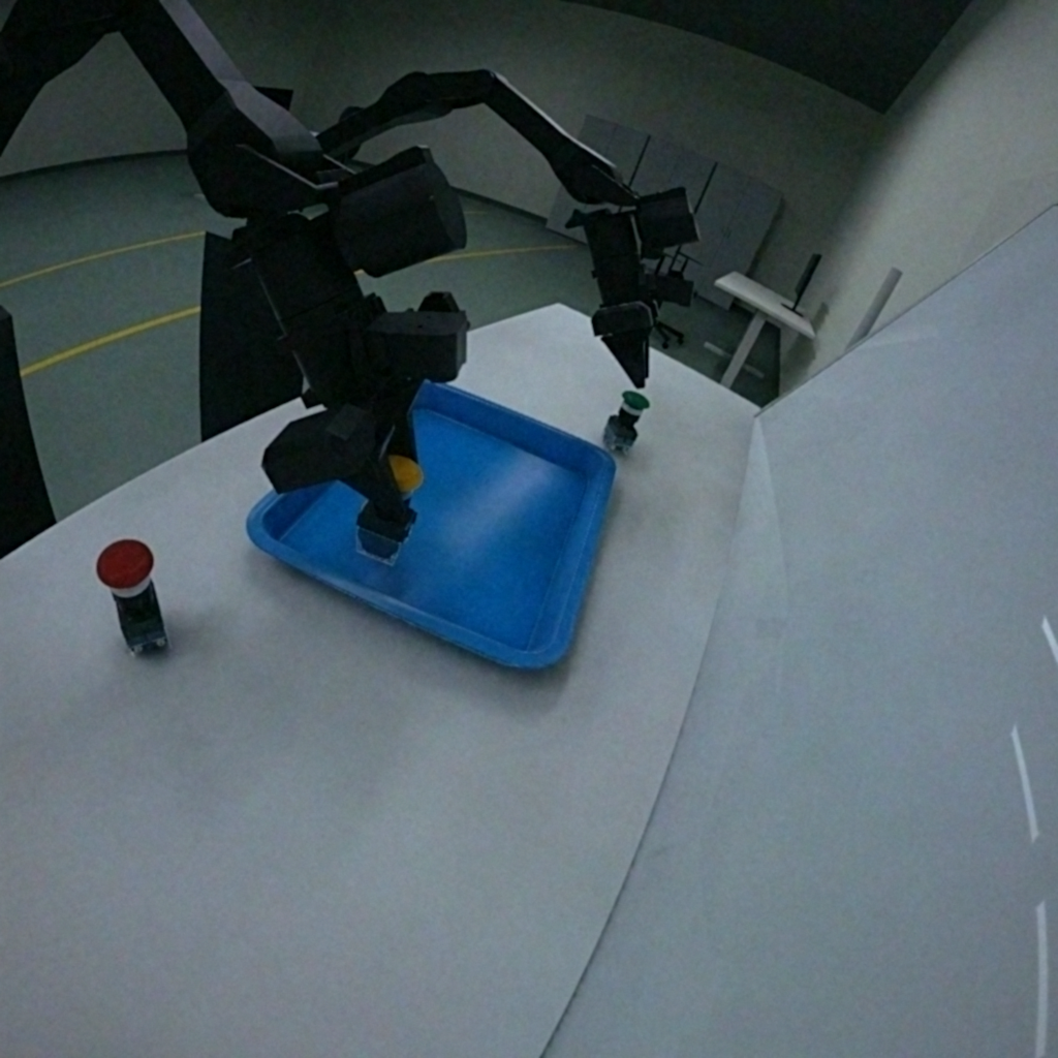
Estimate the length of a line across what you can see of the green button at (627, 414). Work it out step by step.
Physical size ≈ 8.2 cm
Endpoints: (613, 449), (637, 392)
Size in pixels = √((637 - 613)² + (449 - 392)²) = 62 px
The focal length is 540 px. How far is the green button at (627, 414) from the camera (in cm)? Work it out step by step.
Depth = focal length · physical size / size in pixels = 540 · 8.2 / 62 = 71.4 cm
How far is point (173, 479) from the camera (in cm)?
42.6
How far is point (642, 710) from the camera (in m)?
0.411
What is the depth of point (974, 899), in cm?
13.3
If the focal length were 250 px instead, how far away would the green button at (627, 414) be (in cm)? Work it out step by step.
Depth = focal length · physical size / size in pixels = 250 · 8.2 / 62 = 33.1 cm
